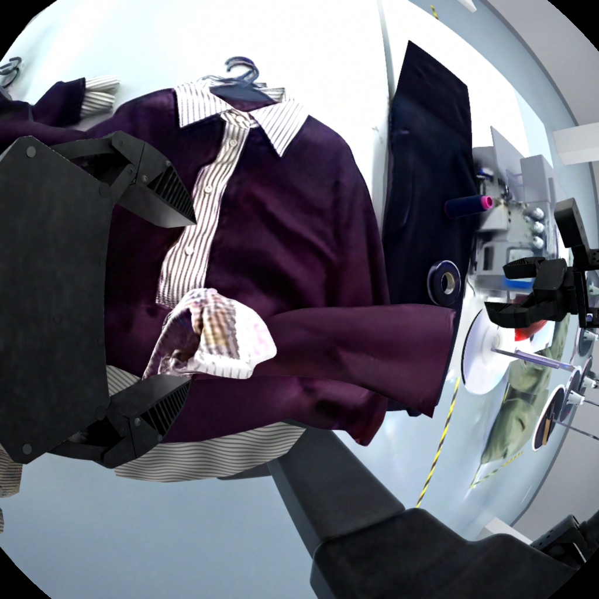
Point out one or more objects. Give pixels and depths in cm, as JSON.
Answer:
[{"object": "dark tape roll", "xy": [448, 295], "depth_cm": 45.4}, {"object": "thread stand", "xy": [562, 395], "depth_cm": 30.5}, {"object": "dark thread spool", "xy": [467, 207], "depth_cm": 40.2}, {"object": "dark maroon garment", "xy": [206, 348], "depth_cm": 24.4}]

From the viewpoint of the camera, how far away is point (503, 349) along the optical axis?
17.77 inches

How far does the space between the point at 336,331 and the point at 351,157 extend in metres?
0.29

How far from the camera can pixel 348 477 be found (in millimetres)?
456

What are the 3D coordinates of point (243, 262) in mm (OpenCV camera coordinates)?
(-76, -50, 353)

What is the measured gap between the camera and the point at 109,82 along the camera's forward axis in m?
0.24

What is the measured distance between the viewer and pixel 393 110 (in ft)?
1.37

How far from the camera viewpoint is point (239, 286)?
34.1cm

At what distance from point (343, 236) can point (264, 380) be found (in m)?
0.24

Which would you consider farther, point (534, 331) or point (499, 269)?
point (534, 331)

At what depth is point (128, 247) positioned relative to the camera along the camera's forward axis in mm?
292

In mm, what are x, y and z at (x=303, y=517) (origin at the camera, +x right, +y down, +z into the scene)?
(8, 401, 380)

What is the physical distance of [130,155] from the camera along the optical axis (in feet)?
0.28

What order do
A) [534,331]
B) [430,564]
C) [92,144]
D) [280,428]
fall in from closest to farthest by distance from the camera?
[92,144], [430,564], [280,428], [534,331]

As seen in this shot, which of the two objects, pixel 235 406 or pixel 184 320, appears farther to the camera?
pixel 235 406

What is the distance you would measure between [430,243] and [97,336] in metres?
0.51

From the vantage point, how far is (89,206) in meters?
0.06

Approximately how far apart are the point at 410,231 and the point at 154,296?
0.42 metres
